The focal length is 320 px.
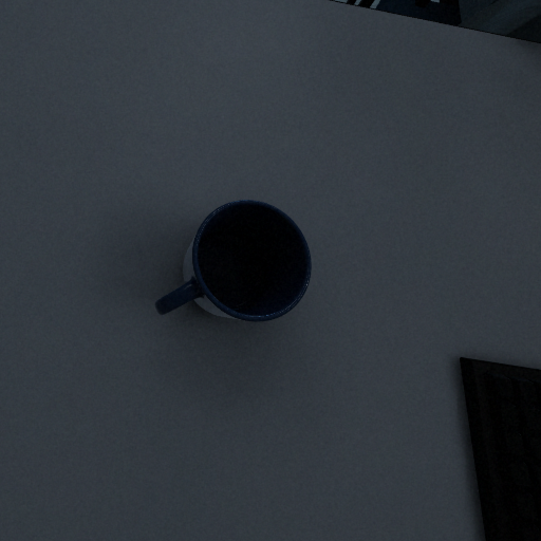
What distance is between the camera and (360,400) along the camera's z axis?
0.344 meters

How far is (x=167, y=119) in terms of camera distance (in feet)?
0.995

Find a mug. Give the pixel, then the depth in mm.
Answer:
(255, 272), 316 mm

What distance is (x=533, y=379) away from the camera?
0.383 metres

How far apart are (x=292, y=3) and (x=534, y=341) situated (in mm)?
441

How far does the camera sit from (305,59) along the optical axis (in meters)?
0.367

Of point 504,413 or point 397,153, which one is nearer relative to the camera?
point 504,413

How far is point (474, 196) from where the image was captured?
41.2 cm

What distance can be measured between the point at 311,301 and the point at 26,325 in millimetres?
254

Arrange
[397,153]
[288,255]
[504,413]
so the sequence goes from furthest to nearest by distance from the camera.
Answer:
[397,153] > [504,413] > [288,255]

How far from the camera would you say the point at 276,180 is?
339 mm

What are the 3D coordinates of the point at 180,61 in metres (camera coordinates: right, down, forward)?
(-0.104, -0.247, 0.313)

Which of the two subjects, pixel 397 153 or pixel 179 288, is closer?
pixel 179 288

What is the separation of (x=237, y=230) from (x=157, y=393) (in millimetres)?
152

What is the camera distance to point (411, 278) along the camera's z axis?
0.375 metres

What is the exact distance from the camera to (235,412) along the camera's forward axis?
1.006 feet

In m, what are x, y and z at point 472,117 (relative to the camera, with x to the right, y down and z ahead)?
(0.221, -0.194, 0.428)

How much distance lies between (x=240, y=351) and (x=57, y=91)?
1.058 feet
